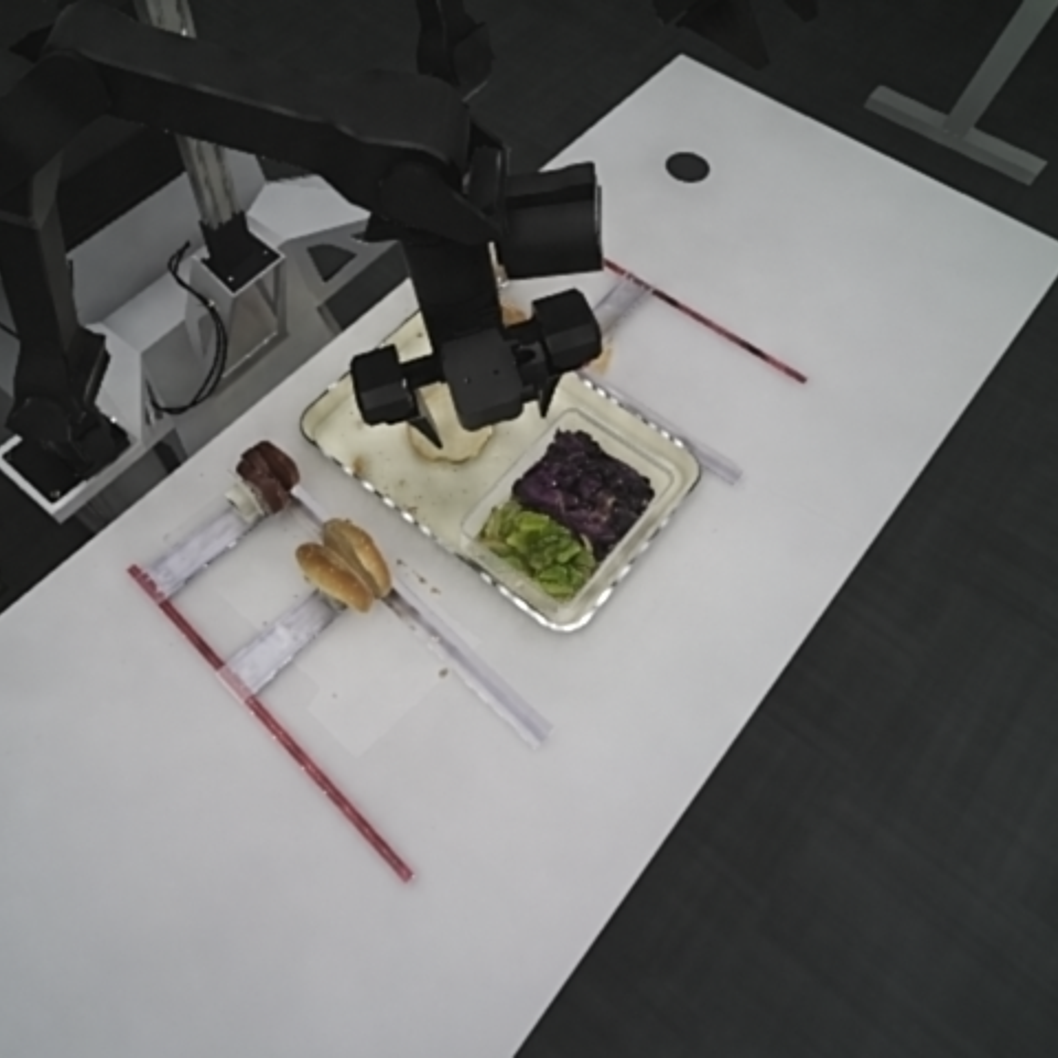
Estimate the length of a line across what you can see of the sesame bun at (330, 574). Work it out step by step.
Physical size ≈ 8.8 cm
Edges: (301, 544), (368, 612)
Size in the image = √((368 - 301)² + (612 - 544)²) = 95 px
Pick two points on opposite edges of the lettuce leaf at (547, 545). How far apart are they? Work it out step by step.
Physical size ≈ 6.2 cm
Edges: (517, 518), (565, 562)
Size in the image = √((565 - 517)² + (562 - 518)²) = 65 px
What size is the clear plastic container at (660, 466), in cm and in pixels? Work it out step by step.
Physical size ≈ 19.8 cm
Edges: (501, 581), (622, 434)
Size in the image = √((622 - 501)² + (581 - 434)²) = 190 px
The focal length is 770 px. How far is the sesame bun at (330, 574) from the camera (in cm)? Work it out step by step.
Distance = focal length × physical size / size in the image = 770 × 8.8 / 95 = 71.3 cm
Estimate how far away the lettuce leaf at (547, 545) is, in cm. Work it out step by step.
Distance = focal length × physical size / size in the image = 770 × 6.2 / 65 = 73.4 cm
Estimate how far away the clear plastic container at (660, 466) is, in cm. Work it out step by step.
Distance = focal length × physical size / size in the image = 770 × 19.8 / 190 = 80.2 cm
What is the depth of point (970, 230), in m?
0.993
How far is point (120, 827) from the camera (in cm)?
66.0
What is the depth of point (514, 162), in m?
2.143
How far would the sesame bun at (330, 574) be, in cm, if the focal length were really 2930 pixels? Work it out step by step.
Distance = focal length × physical size / size in the image = 2930 × 8.8 / 95 = 271.4 cm
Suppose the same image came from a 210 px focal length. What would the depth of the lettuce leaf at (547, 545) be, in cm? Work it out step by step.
Distance = focal length × physical size / size in the image = 210 × 6.2 / 65 = 20.0 cm
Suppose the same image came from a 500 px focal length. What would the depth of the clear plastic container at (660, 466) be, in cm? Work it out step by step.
Distance = focal length × physical size / size in the image = 500 × 19.8 / 190 = 52.1 cm
